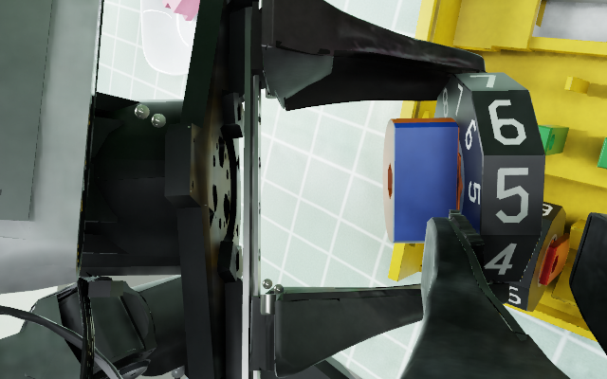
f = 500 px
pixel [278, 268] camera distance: 0.491 meters
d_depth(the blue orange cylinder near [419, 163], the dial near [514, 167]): 0.023 meters
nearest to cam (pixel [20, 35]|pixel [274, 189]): pixel [20, 35]
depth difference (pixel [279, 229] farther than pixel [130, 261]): 0.338 meters
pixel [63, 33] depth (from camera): 0.088 meters
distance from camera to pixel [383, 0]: 0.392 meters
